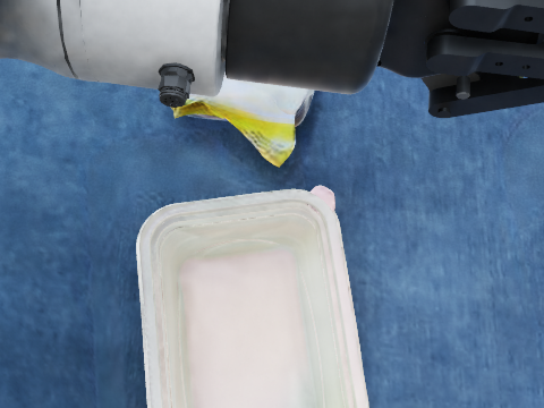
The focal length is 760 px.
### Let me know the depth of pixel (100, 142). Answer in cm. Tell me briefly.
From where the picture was taken, pixel (100, 142) is about 51.8 centimetres away.

### Let me know the depth of pixel (379, 169). Answer in cm. Tell me briefly.
From where the picture was taken, pixel (379, 169) is about 52.3 centimetres away.

### Let me know the depth of pixel (10, 376). Answer in cm. Tell me briefly.
From where the picture was taken, pixel (10, 376) is about 46.0 centimetres away.

### Let me know the depth of pixel (431, 0). Answer in cm. Tell me briefly.
From where the picture was taken, pixel (431, 0) is about 23.9 centimetres away.

### Let me know the depth of pixel (298, 351). Answer in cm. Tell me briefly.
From where the picture was taken, pixel (298, 351) is about 47.5 centimetres away.

### Let me know the depth of pixel (272, 163). Answer in cm. Tell me briefly.
From where the picture was taken, pixel (272, 163) is about 49.9 centimetres away.

### 110 centimetres: is pixel (534, 350) farther than that from the camera?
No.

